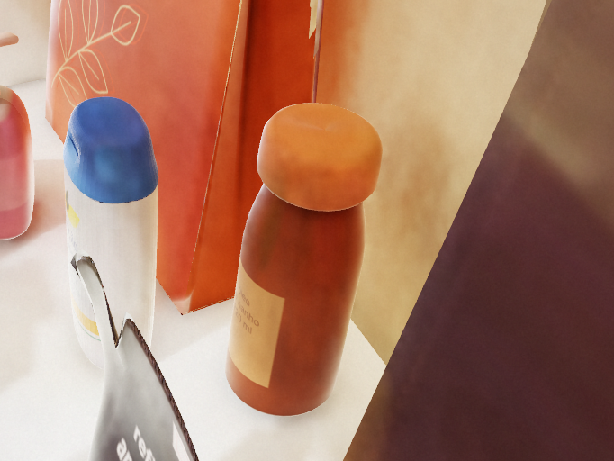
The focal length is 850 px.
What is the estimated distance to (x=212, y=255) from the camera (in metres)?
0.467

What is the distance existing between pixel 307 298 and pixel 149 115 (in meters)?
0.156

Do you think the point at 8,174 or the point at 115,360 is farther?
the point at 8,174

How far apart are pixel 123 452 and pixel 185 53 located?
218mm

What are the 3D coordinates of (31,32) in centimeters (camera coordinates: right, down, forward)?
(-20.0, -14.3, 61.5)

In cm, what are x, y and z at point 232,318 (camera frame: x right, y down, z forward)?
(-3.6, 4.3, 41.6)

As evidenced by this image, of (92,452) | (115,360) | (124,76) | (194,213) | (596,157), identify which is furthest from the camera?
(124,76)

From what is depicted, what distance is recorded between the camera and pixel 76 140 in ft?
1.193

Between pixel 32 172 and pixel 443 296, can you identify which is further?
pixel 32 172

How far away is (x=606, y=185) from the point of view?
23.7 centimetres

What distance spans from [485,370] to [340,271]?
10.1 centimetres

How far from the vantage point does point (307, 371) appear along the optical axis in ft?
1.333

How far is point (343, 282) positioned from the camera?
0.377m

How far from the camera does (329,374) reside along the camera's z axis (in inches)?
16.54

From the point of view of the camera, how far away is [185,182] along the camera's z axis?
44.3cm

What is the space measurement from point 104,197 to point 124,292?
0.181 ft

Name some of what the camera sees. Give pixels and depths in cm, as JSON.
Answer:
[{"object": "reddish-brown bottle", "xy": [288, 242], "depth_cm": 36.1}]

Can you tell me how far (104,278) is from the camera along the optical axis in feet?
1.278
